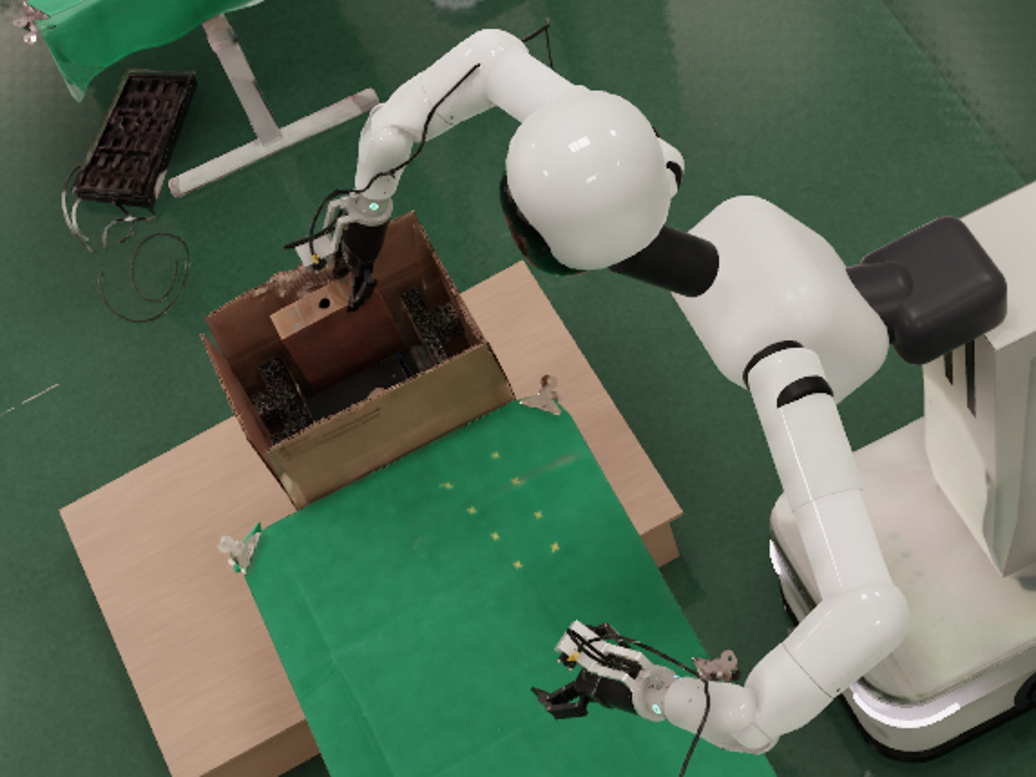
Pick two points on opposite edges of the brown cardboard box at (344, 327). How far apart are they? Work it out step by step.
Actual size ≈ 18.0 cm
Endpoints: (291, 356), (385, 306)
Size in pixels = sqrt((385 - 291)^2 + (356 - 306)^2) = 106 px
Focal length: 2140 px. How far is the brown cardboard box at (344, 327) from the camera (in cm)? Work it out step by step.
Depth = focal length * actual size / size in pixels = 2140 * 18.0 / 106 = 363.4 cm
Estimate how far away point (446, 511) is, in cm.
349.9
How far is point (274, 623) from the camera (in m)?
3.468
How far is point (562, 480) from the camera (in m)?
3.478
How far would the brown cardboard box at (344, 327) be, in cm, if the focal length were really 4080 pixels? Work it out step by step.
Depth = focal length * actual size / size in pixels = 4080 * 18.0 / 106 = 692.8 cm
